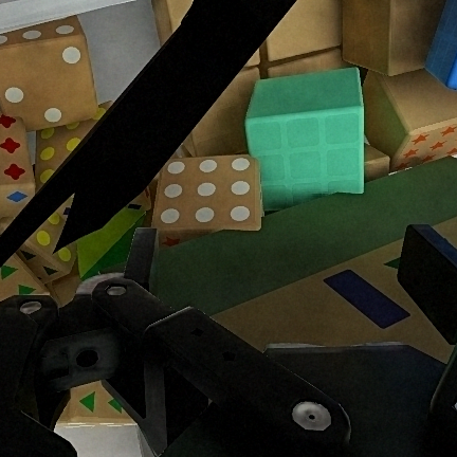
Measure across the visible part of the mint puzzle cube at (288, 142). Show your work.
True span ≈ 5.9 cm
Edge pixels: (247, 148), (363, 132)
Span in pixels = sqrt((363 - 247)^2 + (148 - 132)^2) = 117 px
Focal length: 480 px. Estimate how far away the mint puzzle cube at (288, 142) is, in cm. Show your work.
Depth = focal length * true span / span in pixels = 480 * 5.9 / 117 = 24.2 cm
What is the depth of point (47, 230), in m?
0.307
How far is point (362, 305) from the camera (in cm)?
18.9
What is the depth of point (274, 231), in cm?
23.4
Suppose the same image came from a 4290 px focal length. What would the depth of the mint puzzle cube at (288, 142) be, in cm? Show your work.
Depth = focal length * true span / span in pixels = 4290 * 5.9 / 117 = 216.3 cm
